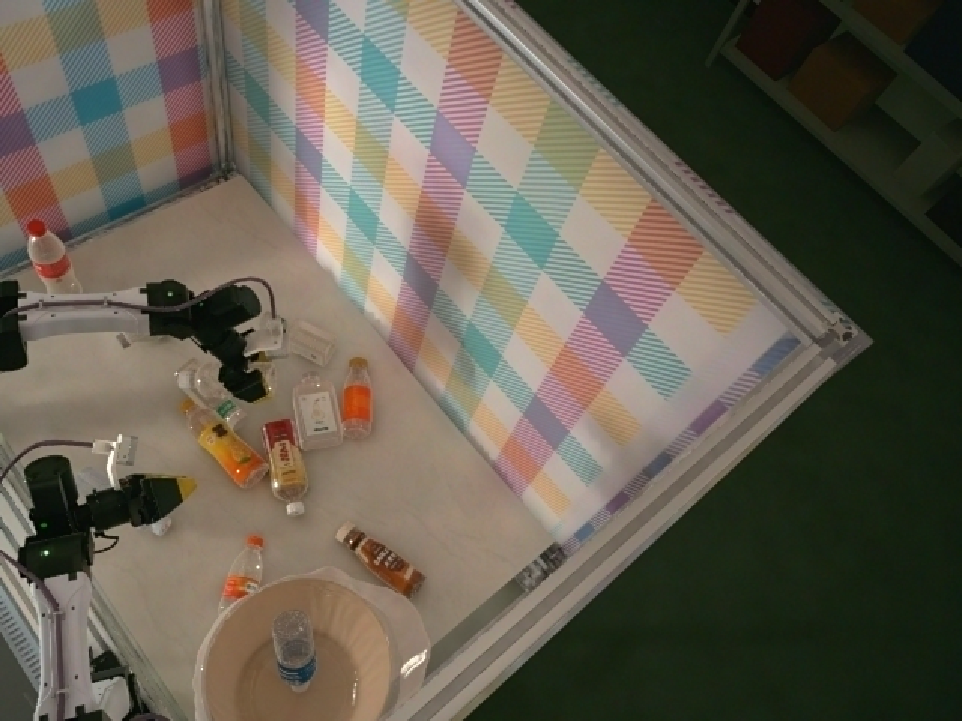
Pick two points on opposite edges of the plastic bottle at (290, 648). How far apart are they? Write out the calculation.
Actual size ≈ 6.1 cm
Edges: (275, 651), (313, 646)
Apparent size = √((313 − 275)² + (651 − 646)²) = 38 px
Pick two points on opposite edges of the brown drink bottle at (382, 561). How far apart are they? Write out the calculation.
Actual size ≈ 17.3 cm
Edges: (345, 533), (419, 589)
Apparent size = √((419 − 345)² + (589 − 533)²) = 93 px
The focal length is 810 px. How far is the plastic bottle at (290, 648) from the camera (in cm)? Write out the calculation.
Depth = focal length × actual size / apparent size = 810 × 6.1 / 38 = 130.0 cm
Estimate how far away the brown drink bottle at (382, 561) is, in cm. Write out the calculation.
Depth = focal length × actual size / apparent size = 810 × 17.3 / 93 = 150.7 cm
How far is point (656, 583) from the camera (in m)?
2.435
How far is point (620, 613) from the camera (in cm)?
237.0
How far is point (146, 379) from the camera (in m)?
1.621
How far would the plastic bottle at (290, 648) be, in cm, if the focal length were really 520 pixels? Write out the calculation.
Depth = focal length × actual size / apparent size = 520 × 6.1 / 38 = 83.5 cm
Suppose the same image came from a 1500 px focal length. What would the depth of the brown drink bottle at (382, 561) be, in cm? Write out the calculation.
Depth = focal length × actual size / apparent size = 1500 × 17.3 / 93 = 279.0 cm
